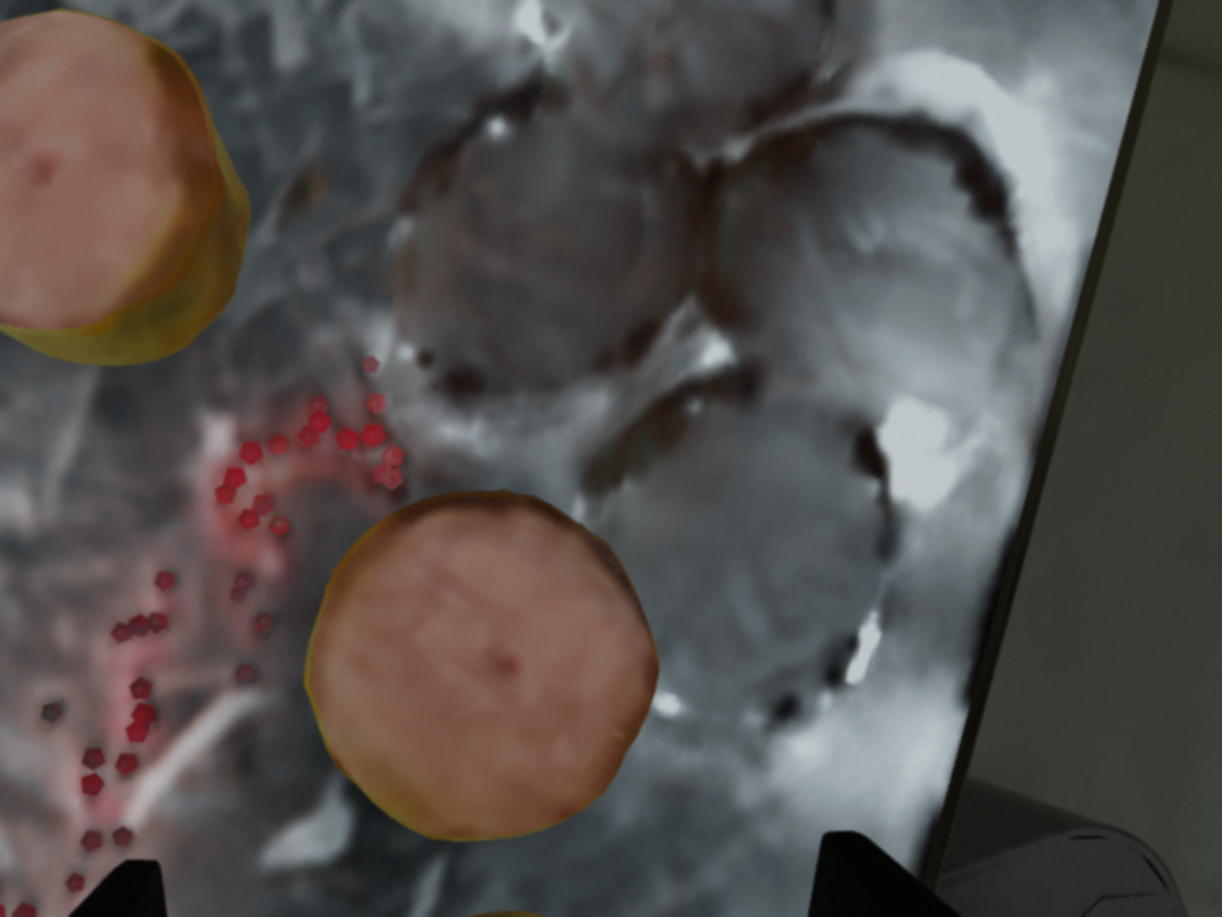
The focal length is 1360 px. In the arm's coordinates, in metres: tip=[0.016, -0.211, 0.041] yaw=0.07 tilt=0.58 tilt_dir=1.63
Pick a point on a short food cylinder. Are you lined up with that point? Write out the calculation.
Short food cylinder: at (543, 663)
Going straight down, the gripper lands at: (476, 827)
Error right in the picture ≈ 0.007 m
Error up in the picture ≈ 0.018 m
Picture right, in the arm's axes = (cos(yaw), sin(yaw)) = (cos(0.07), sin(0.07)) = (0.998, 0.070)
Picture up, in the arm's axes = (-sin(yaw), cos(yaw)) = (-0.070, 0.998)
Move = error right × picture right + error up × picture up = 0.007 × (0.998, 0.070) + 0.018 × (-0.070, 0.998) = (0.006, 0.018) m
New position = tip + move = (0.016, -0.211) + (0.006, 0.018) = (0.022, -0.193) m
Length of the move = √(0.006² + 0.018²) = 0.019 m
Lined up (within 0.02 m)? 0.019 < 0.02, so yes
